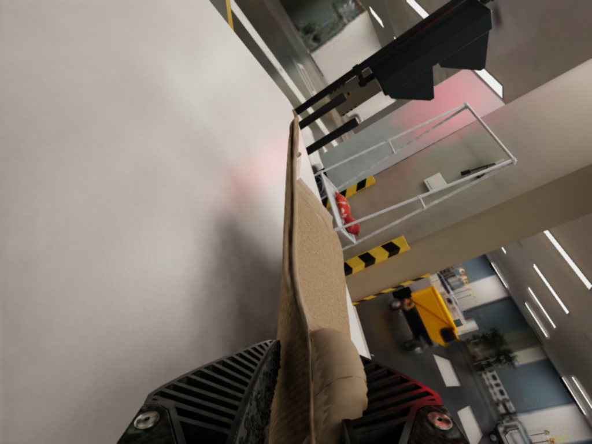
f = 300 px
### Of the two, the brown towel near column 319, row 302 and the rack near column 346, row 233, which is closest to the camera?
the brown towel

### point column 44, row 232 further than 0.09 meters from cam
Return a boolean.
true

### Of the two, point column 240, row 264 and point column 7, row 258, which is closest to the camera?
point column 7, row 258

### From this vantage point, how far off is point column 247, row 353?
0.103 meters

### Relative to the camera, is point column 100, row 239 nearer than point column 158, row 396? Return a boolean.
false

